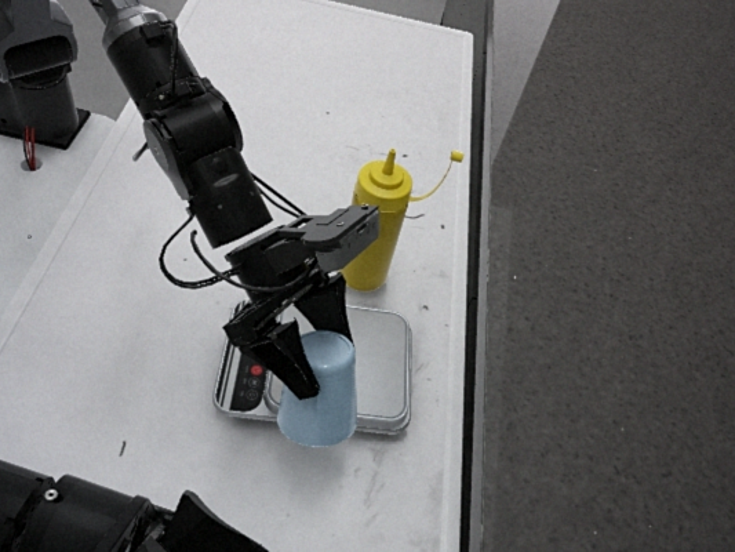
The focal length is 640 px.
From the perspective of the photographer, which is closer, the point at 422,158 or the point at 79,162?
the point at 79,162

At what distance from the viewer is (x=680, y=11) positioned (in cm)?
119.8

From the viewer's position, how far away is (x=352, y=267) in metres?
0.759

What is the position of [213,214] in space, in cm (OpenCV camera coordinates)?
(-12.3, -4.9, 51.5)

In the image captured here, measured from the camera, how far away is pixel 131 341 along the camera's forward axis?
2.301 ft

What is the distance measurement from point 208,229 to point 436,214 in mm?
438

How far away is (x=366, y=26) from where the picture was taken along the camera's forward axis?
1.160m

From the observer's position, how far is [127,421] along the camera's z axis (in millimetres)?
647

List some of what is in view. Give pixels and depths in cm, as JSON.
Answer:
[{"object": "yellow squeeze bottle cap", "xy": [384, 184], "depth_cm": 66.5}, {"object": "light blue cup", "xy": [337, 407], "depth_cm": 56.0}]

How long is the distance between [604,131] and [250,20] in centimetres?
62.3

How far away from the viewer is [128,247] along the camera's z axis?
2.549 ft

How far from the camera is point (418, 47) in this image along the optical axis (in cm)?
114.8

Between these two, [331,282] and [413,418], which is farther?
[413,418]

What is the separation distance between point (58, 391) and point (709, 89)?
1046mm

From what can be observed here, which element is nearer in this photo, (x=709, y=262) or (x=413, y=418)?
(x=413, y=418)

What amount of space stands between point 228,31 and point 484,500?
869 millimetres

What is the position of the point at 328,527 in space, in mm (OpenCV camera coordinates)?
(-37, 240, 614)

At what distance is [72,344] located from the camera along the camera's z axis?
68.9 centimetres
